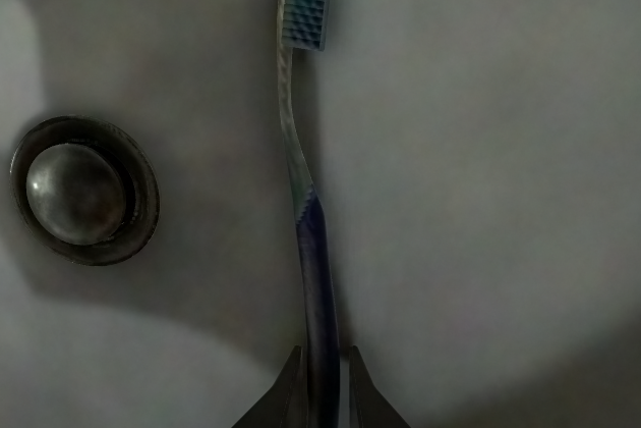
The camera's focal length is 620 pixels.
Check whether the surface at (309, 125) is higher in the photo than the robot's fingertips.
Yep.

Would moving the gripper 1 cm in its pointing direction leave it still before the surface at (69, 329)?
yep

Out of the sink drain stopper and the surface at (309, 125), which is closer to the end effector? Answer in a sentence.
It's the surface at (309, 125) that's closer.

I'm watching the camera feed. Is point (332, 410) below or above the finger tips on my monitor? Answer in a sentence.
Point (332, 410) appears below the finger tips in the camera image.

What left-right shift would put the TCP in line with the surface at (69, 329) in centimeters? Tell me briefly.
Around 10.3 cm to the left.

